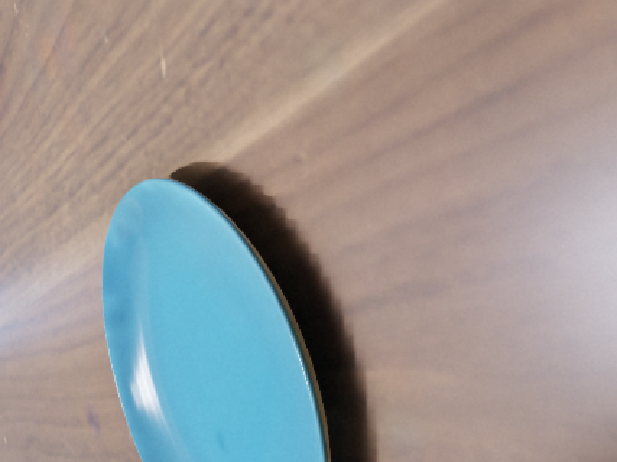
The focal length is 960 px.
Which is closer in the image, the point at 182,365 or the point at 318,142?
the point at 318,142

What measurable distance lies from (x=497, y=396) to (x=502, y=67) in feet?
0.171

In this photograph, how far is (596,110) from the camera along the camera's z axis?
0.410ft

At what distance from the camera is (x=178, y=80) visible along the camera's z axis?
215mm

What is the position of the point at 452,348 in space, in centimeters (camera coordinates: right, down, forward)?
(2.4, 1.9, 15.9)

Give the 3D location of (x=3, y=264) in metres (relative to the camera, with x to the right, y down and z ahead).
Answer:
(-0.115, 0.013, 0.358)

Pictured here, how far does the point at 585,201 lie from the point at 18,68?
21.7 centimetres

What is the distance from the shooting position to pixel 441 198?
153mm

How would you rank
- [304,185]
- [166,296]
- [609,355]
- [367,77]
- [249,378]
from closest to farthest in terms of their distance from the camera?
[609,355]
[367,77]
[304,185]
[249,378]
[166,296]

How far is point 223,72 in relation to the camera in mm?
198

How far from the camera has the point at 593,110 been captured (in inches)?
4.93

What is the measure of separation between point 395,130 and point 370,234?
2.1cm

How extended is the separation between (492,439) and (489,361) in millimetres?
14

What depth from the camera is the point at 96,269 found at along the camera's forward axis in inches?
11.09

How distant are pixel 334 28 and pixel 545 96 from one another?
47mm

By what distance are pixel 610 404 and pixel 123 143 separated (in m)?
0.151

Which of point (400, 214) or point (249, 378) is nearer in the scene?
point (400, 214)

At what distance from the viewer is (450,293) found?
0.512 ft

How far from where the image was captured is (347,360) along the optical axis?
0.605ft

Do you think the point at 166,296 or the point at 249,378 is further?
the point at 166,296

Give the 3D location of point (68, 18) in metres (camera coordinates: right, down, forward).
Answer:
(-0.065, -0.058, 0.257)

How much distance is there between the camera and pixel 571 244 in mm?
133

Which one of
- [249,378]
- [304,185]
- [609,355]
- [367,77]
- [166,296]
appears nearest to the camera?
[609,355]
